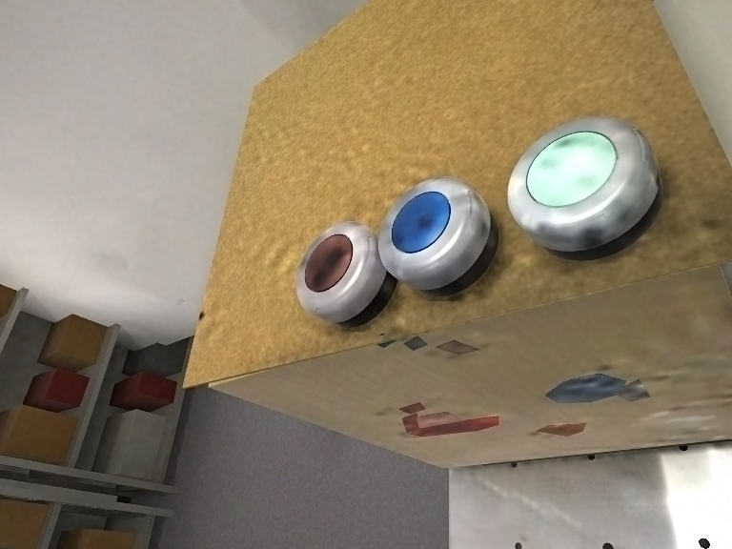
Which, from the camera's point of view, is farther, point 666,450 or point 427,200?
point 666,450

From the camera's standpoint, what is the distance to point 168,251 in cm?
186.5

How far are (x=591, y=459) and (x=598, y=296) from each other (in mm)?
410

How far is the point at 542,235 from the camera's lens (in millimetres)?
258

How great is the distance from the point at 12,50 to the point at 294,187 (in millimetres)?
1079

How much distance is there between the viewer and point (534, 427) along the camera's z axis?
1.693 feet

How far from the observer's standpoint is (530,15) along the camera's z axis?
388 mm

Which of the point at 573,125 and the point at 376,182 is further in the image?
the point at 376,182

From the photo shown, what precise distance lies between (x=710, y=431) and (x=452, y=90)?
16.38 inches

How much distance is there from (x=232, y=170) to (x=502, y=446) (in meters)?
1.153

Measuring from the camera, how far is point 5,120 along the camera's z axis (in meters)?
1.350

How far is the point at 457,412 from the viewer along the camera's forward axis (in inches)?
19.01

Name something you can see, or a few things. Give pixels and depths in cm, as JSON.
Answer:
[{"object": "blue button lens", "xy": [412, 234], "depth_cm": 30.6}, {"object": "red button lens", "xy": [318, 278], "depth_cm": 34.7}, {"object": "light green button lens", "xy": [560, 175], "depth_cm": 25.6}, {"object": "silver button", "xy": [559, 233], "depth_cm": 25.0}]

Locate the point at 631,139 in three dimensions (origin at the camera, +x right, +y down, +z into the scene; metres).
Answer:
(0.127, -0.064, 0.243)

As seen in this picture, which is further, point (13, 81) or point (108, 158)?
point (108, 158)

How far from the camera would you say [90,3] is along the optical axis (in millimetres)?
1056

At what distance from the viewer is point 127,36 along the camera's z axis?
1118 millimetres

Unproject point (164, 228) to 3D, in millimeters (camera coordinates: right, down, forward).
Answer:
(-690, -158, 1741)
